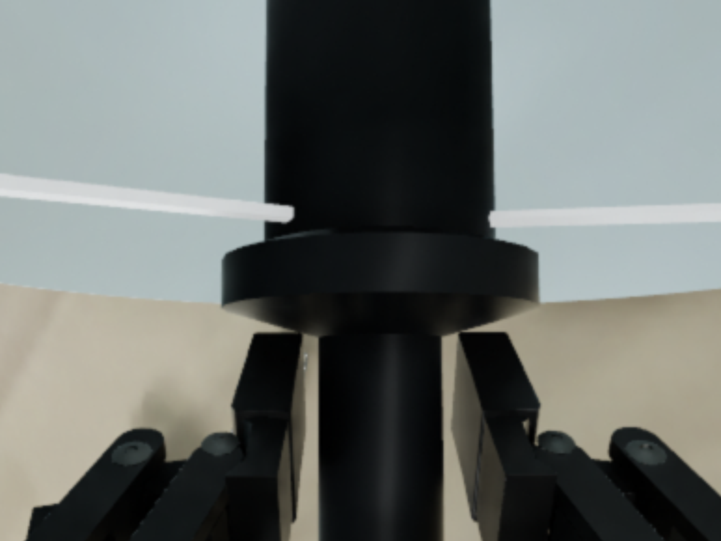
Distance of the spot at pixel column 23, row 122 relative to the spot at pixel column 364, row 275 (centimeters)?
Answer:
8.7
From where this photo was taken, how far away is the spot at pixel column 407, row 105 (centimeters)?
Answer:
9.5
Need depth of the spot at pixel column 155, row 185 from the camera. (Unit: centimeters)
Answer:
16.3
Who's closer to the camera, the spot at pixel column 23, row 122 or the spot at pixel column 440, row 176?
Answer:
spot at pixel column 440, row 176
How long would a straight line from the spot at pixel column 462, row 383 to the spot at pixel column 440, row 176 be (centimeters)?
Answer:
3.1
How much farther into the scene does the spot at pixel column 462, row 383 lie than the spot at pixel column 157, row 515 (centimeters)?
Answer:
3.1
What's the distance from my viewpoint to the spot at pixel column 364, row 275 (centimeters)?
Answer:
8.6
